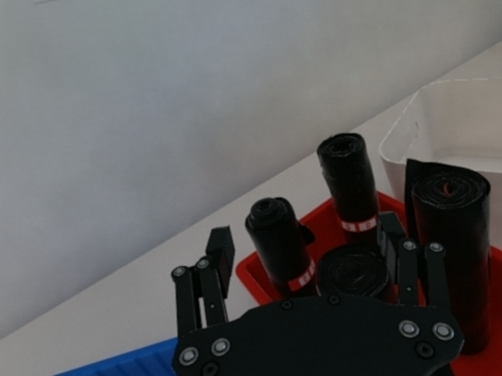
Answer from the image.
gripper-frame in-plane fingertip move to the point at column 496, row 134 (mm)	right 277; down 80
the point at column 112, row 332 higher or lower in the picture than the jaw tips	lower
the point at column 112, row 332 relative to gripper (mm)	left 218; down 275; forward 149
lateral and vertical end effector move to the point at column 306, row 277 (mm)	right 9; down 115
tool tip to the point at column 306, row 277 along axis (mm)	78
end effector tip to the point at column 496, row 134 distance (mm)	408
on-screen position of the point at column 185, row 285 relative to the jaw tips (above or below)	below
